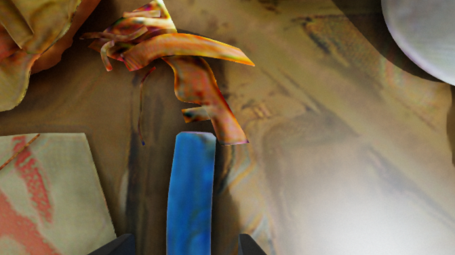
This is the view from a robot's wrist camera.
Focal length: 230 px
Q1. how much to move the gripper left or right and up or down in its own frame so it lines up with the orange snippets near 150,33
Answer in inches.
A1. Left by 0.6 inches and up by 2.6 inches

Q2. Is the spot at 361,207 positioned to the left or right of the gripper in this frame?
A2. Right

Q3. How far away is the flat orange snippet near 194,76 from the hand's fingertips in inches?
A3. 2.2 inches

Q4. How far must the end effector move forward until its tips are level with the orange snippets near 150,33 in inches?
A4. 1.1 inches

